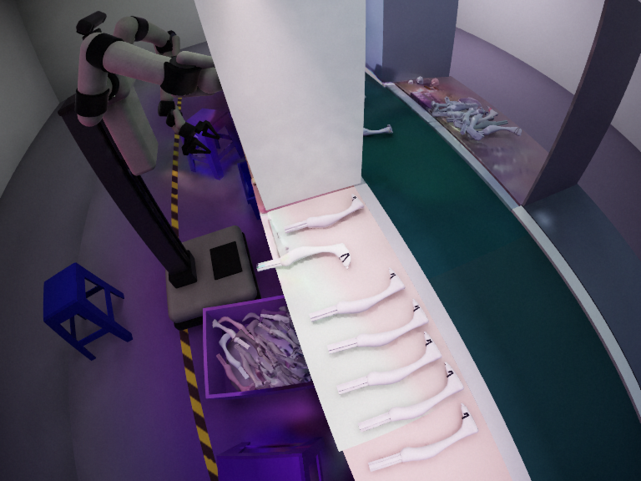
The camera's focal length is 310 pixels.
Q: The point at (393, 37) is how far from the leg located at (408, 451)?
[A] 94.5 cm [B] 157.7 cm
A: [B] 157.7 cm
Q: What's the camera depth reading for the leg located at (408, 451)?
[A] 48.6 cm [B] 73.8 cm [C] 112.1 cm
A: [A] 48.6 cm
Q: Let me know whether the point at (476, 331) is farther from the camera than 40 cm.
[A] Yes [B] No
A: [A] Yes
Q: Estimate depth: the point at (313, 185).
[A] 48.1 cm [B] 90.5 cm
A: [B] 90.5 cm
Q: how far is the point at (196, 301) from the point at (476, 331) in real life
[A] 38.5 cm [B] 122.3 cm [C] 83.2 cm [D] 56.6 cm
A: [B] 122.3 cm
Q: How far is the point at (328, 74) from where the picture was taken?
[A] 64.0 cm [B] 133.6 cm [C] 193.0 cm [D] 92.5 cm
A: [A] 64.0 cm
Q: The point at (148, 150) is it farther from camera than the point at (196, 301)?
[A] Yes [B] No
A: [B] No
